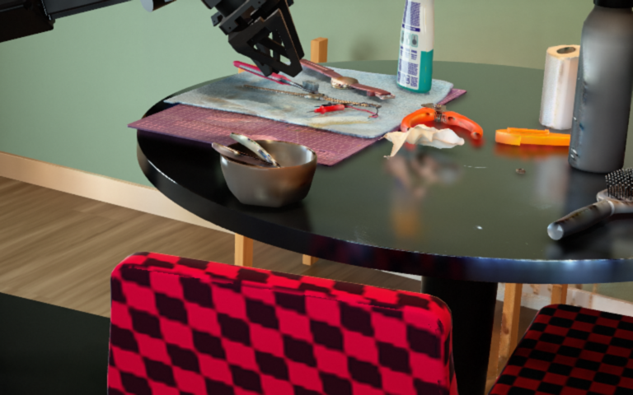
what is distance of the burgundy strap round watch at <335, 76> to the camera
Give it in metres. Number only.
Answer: 2.02
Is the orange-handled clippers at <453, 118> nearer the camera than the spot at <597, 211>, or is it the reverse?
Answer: spot at <597, 211>
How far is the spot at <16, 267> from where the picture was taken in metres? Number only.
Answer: 3.29
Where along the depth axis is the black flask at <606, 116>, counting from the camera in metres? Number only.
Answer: 1.65
